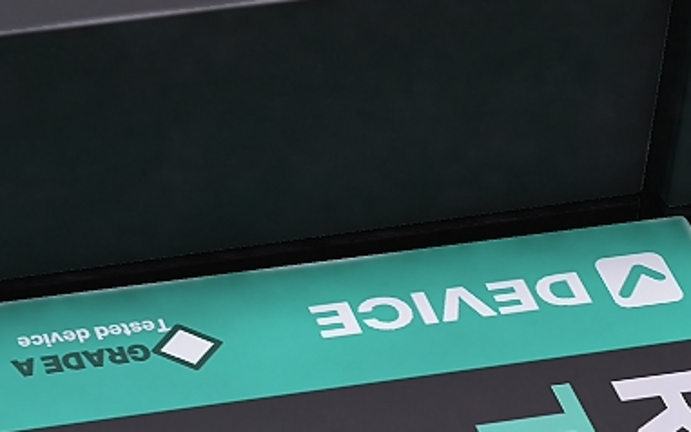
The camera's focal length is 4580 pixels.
(1) Estimate how far the point at <86, 411> lies from the point at <68, 144> in the physical scene. Roughly is fine. Say it as you would aloud.
Solution: three centimetres
(2) The point at <650, 204> closer than 30 centimetres to the lens?
Solution: no
(3) From where this photo was taken, how far away is the point at <526, 349>? Roughly is fine. Say it as you would aloud.
Solution: fifty-nine centimetres
(4) what depth is the point at <679, 220> at
Roughly is fine. Say it as you would aloud.
Solution: sixty-two centimetres
